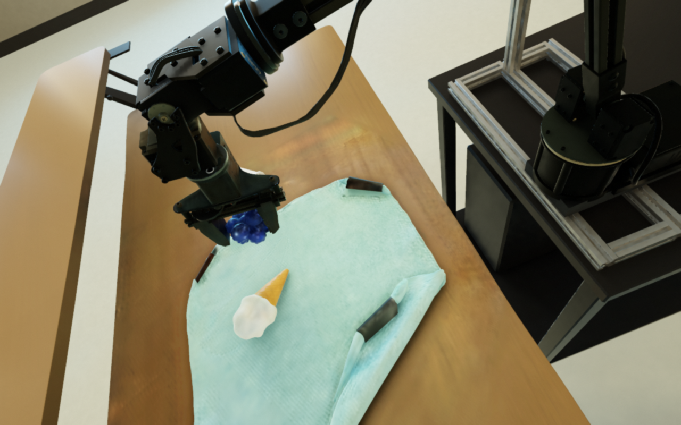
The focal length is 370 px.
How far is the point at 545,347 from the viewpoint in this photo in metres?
0.71

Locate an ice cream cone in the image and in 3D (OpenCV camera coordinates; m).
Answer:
[256, 313], at (-0.087, 0.104, 0.381)

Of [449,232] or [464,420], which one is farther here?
[449,232]

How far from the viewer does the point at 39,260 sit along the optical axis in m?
0.38

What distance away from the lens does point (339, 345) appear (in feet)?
1.25

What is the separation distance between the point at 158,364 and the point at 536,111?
64.5cm

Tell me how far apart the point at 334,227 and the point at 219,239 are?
144mm

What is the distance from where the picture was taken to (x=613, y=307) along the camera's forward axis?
2.766 ft

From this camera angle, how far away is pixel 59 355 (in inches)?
12.51

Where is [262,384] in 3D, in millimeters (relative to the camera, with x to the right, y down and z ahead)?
(-80, 177, 378)

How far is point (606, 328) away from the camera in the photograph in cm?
82.5

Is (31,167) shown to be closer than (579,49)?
Yes

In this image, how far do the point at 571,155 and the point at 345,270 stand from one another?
274 millimetres

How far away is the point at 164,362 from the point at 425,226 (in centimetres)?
34.1

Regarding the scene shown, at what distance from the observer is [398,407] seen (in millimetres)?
338

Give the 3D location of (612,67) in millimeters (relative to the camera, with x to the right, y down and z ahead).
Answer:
(241, -129, 325)

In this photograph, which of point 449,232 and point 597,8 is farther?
point 449,232

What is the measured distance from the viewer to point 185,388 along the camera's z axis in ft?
1.31
